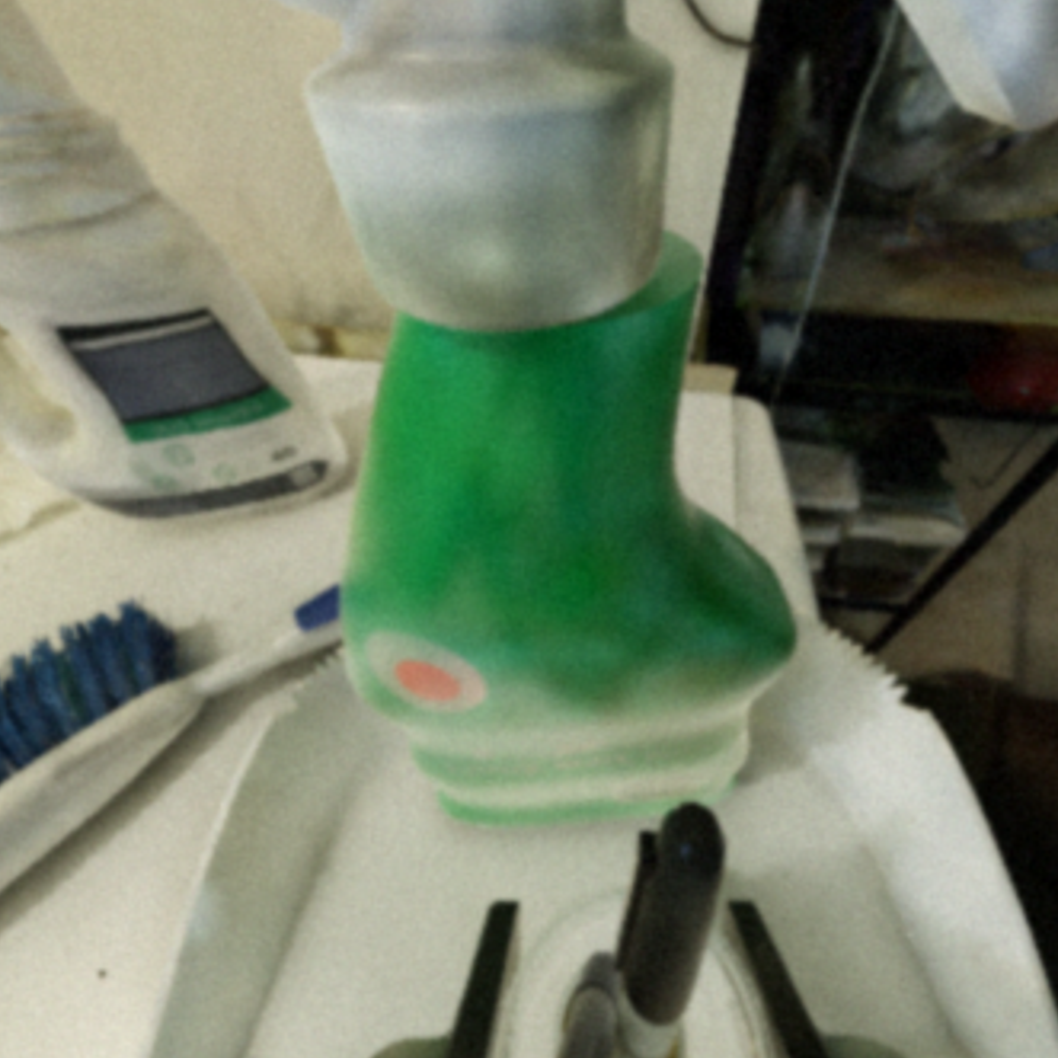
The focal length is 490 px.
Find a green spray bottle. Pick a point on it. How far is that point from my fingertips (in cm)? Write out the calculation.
Where the fingertips would meet: pixel (622, 937), depth: about 10.5 cm
Green spray bottle: pixel (525, 548), depth: about 6.9 cm
Forward = object depth - fingertip depth = 6.9 - 10.5 = -3.6 cm
Right of the fingertips: about -1.6 cm
Down from the fingertips: about -8.6 cm
Total distance = sqrt(forward^2 + right^2 + down^2) = sqrt((-3.6)^2 + (-1.6)^2 + (-8.6)^2) = 9.5 cm
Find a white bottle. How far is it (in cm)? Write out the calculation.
Pixel: (218, 429)
Edge pixels: (9, 449), (227, 255)
Size in the image = sqrt((227 - 9)^2 + (449 - 255)^2) = 292 px
True size: about 14.7 cm
Depth = focal length * true size / size in the image = 490 * 14.7 / 292 = 24.7 cm
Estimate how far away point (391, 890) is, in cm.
17.9
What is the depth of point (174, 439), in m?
0.250
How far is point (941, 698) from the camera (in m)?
1.266
